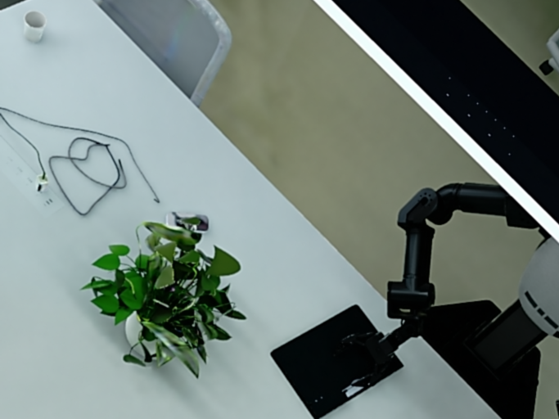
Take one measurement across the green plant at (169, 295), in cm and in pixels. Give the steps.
Actual size ≈ 35.8 cm
Opposite edges: (126, 336), (221, 248)
Apparent size = sqrt((221 - 126)^2 + (336 - 248)^2) = 129 px
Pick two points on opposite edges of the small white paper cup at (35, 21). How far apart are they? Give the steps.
Actual size ≈ 9.1 cm
Opposite edges: (35, 10), (35, 41)
Apparent size = 41 - 10 = 31 px
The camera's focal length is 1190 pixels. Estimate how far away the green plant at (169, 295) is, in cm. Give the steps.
Distance from the camera = focal length * actual size / apparent size = 1190 * 35.8 / 129 = 330.2 cm
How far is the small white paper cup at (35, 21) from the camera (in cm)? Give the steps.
Distance from the camera = focal length * actual size / apparent size = 1190 * 9.1 / 31 = 349.3 cm
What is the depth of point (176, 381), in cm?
323.9
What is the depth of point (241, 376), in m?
3.308
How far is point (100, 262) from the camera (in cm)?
309.2
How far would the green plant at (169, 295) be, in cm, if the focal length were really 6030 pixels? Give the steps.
Distance from the camera = focal length * actual size / apparent size = 6030 * 35.8 / 129 = 1673.4 cm
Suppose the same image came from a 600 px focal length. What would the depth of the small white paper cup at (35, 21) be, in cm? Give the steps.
Distance from the camera = focal length * actual size / apparent size = 600 * 9.1 / 31 = 176.1 cm
